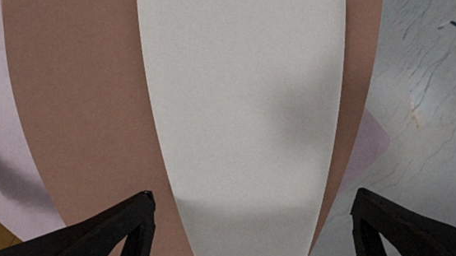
end effector tip to the spot at 50,57 distance (centimeters) ... 11.4
jaw tips to the spot at 101,73 forward along the gripper's pointing direction (centimeters) ... 1.4
lateral correction for the spot at 101,73 ... left
the spot at 101,73 vert. offset from the gripper axis, wrist cam (centimeters; count down as positive) ... -5.4
